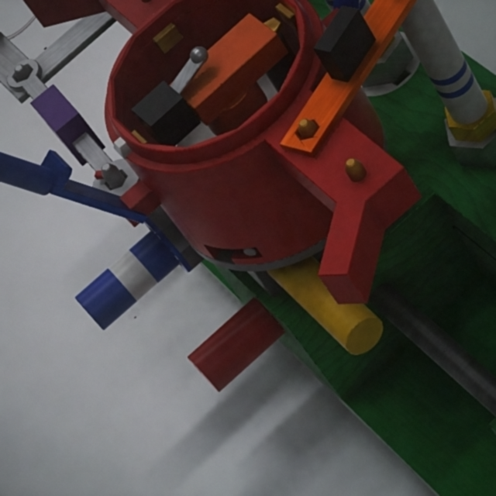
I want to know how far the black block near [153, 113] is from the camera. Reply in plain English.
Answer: I'd estimate 25 in.
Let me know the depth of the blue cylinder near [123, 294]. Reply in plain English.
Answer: About 28 in from the camera.
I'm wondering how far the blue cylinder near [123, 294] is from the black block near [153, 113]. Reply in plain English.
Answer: Just about 3 in.
